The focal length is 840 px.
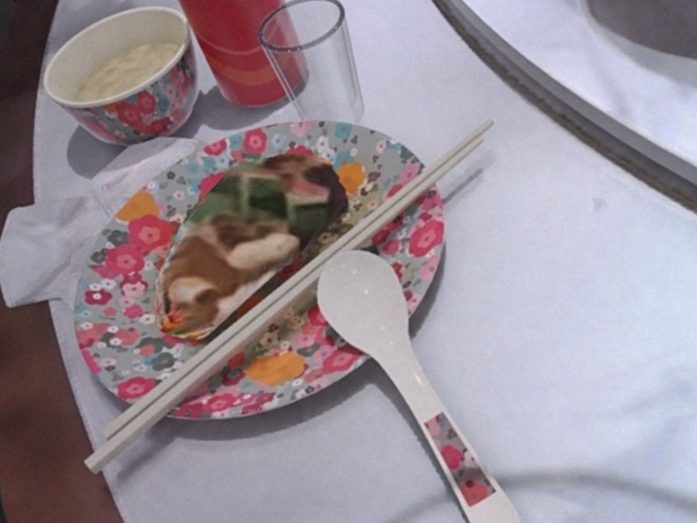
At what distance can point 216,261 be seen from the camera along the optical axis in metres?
0.456

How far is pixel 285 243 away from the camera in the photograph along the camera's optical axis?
0.454 m

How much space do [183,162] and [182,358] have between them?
14.5 cm

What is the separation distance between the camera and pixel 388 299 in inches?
15.96

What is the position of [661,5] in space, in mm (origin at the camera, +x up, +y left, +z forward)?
(150, -183, 495)

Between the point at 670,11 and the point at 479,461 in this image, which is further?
the point at 670,11

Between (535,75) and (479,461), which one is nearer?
(479,461)

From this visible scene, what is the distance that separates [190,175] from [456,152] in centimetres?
17.2

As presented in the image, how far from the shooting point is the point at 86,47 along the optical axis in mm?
610

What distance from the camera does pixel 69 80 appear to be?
600 millimetres

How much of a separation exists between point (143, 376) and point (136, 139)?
205 mm

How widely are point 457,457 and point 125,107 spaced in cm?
32.6

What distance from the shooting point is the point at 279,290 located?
0.430 metres

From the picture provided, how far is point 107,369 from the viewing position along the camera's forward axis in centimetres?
43.7

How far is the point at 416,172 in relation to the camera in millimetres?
472

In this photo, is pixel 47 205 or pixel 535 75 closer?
pixel 535 75

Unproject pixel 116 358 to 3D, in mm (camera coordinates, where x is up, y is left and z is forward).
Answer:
(-51, 123, 445)
